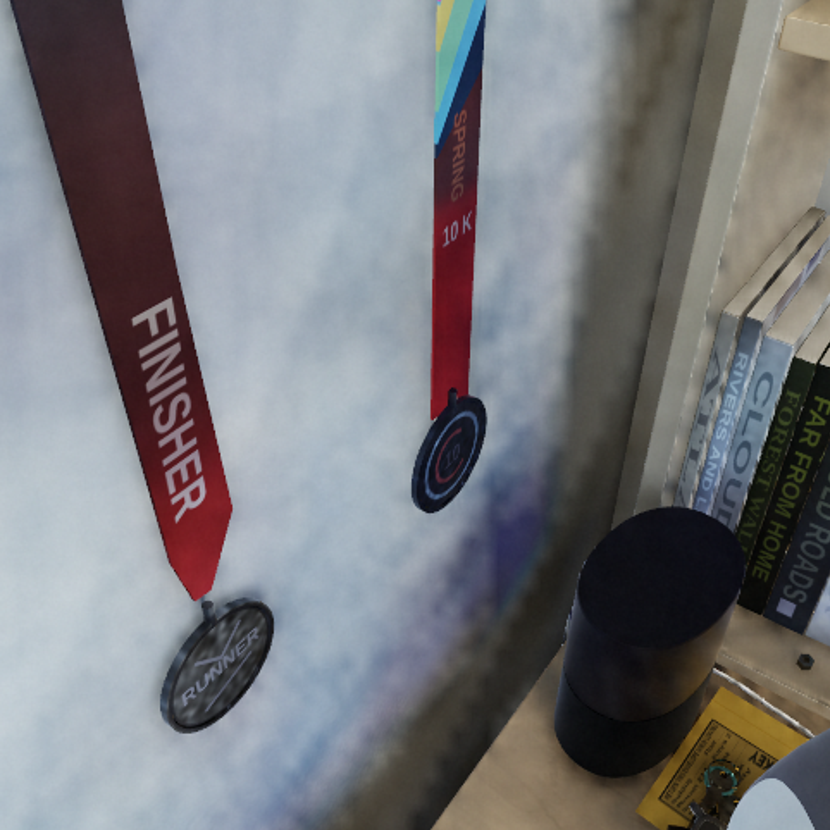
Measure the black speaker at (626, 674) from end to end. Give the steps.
Actual size ≈ 20.0 cm
Edge pixels: (593, 772), (685, 508)
Size in pixels = √((685 − 593)² + (772 − 508)²) = 280 px
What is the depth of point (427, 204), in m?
0.49
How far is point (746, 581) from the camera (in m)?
0.77
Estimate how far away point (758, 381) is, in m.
0.65
